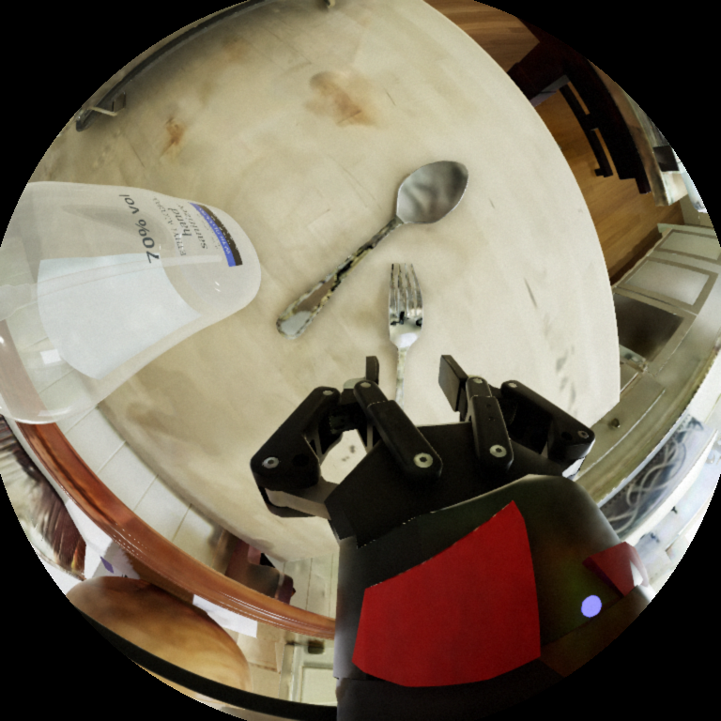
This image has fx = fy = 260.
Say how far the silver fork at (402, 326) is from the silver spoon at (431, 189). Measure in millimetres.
110
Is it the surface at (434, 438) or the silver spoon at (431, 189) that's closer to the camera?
surface at (434, 438)
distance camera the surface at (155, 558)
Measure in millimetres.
143
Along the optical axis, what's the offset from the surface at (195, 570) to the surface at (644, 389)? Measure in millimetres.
283
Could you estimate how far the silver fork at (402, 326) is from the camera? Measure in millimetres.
193
